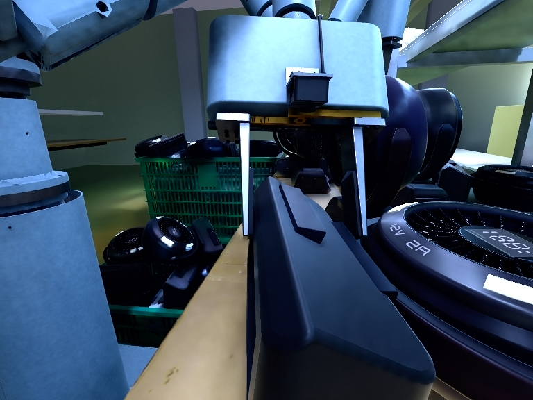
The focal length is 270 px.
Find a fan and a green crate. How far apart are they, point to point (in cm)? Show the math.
Fan: pixel (162, 237), depth ≈ 88.4 cm
Green crate: pixel (155, 317), depth ≈ 85.8 cm
Gap across the image ≈ 25.1 cm
Depth gap = 88.4 - 85.8 = 2.6 cm
Straight-line distance = √(gap across the image² + depth gap²) = √(25.1² + 2.6²) = 25.2 cm
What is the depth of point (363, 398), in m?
0.093
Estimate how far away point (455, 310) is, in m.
0.145
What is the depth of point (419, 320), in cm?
14.4
